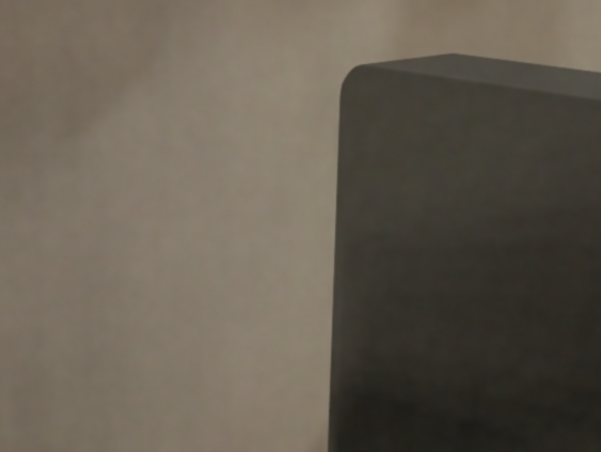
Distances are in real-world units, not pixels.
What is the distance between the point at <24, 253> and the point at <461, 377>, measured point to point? 2 inches.
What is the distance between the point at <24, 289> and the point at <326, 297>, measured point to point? 2 inches.
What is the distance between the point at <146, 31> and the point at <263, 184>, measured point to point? 1 inch.
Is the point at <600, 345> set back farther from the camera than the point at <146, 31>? No.
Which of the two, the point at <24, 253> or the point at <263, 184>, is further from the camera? The point at <263, 184>.
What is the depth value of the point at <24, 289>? 4 inches.
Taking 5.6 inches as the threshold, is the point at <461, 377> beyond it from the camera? No.
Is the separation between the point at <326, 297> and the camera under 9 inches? Yes.
